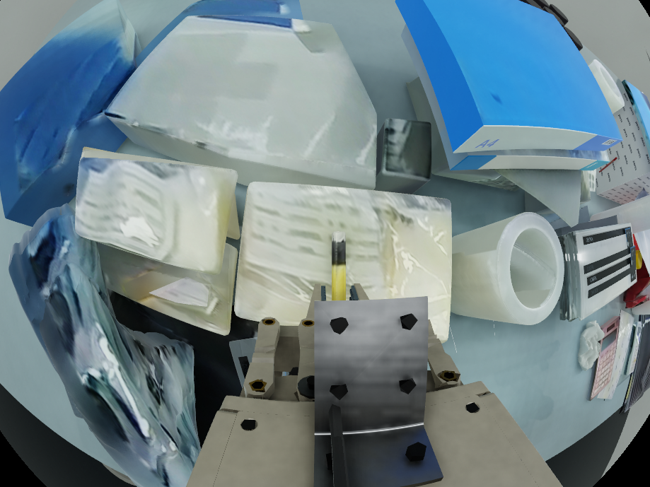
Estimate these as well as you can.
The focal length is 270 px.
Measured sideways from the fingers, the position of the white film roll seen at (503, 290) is 5.7 inches to the right.
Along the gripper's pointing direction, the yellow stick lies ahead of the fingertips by 0.8 inches.
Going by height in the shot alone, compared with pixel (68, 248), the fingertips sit lower.
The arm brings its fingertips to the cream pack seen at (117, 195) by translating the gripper 7.0 inches to the left, 2.9 inches up and 0.3 inches forward.
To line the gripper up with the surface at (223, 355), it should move 4.9 inches to the left and 4.6 inches down.
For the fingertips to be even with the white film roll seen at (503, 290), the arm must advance 0.3 inches.
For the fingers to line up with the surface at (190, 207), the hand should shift 4.4 inches to the left.
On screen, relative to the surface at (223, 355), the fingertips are higher.
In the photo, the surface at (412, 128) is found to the right of the gripper.
